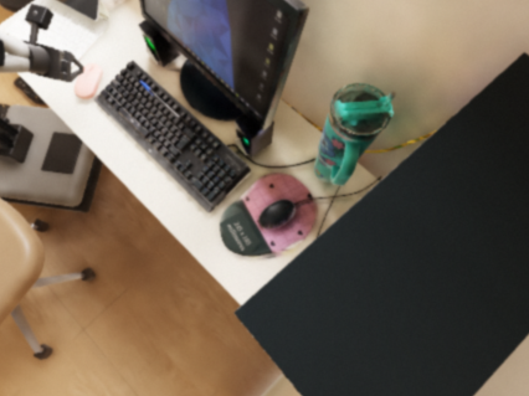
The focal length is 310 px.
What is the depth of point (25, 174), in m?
1.432
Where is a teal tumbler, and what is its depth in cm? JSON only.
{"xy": [339, 158], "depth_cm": 61.8}
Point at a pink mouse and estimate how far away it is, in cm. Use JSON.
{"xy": [87, 90], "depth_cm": 83.4}
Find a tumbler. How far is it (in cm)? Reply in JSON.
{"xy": [368, 118], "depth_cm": 54.2}
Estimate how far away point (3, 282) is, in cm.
102.8
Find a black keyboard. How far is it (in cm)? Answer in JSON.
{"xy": [204, 171], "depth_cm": 74.8}
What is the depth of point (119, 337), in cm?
143.1
